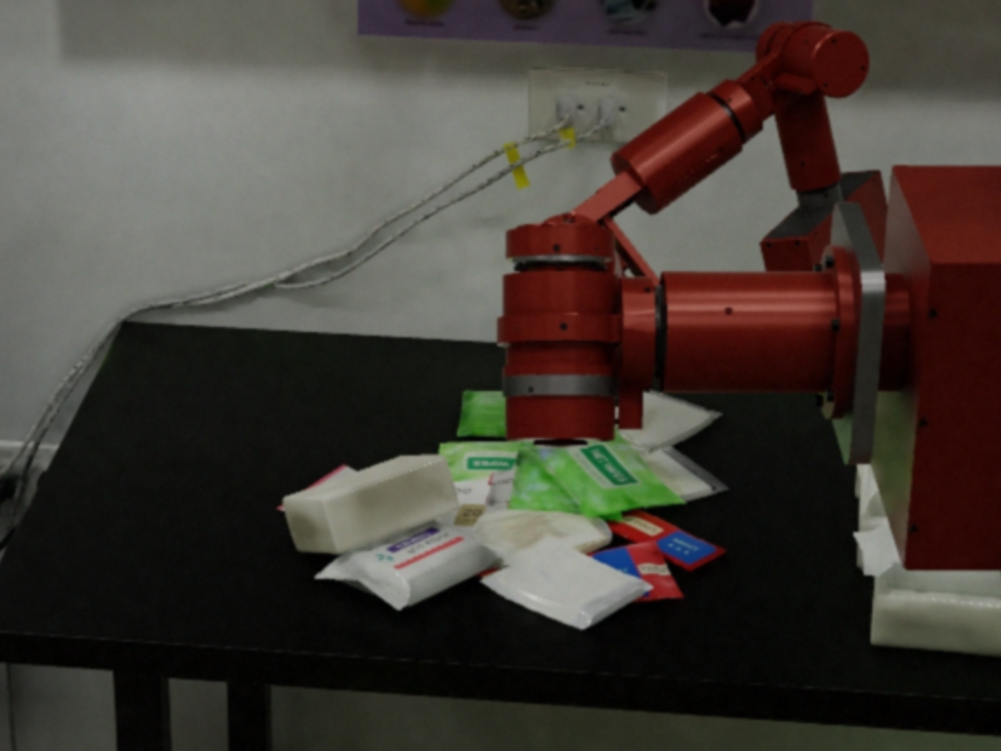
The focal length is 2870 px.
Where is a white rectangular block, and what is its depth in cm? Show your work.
Position in the image: (329, 510)
Endpoints: (290, 533), (451, 476)
Span in the image = sqrt((451 - 290)**2 + (533 - 476)**2) = 171 px
Actual span ~ 14.6 cm
Depth = focal length * actual span / span in the image = 2870 * 14.6 / 171 = 245.0 cm
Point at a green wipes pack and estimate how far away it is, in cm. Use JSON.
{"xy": [536, 487], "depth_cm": 250.9}
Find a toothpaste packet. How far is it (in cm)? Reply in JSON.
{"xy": [629, 562], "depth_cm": 240.5}
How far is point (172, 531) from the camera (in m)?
2.472
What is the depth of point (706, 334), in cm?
190.3
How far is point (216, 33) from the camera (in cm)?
271.3
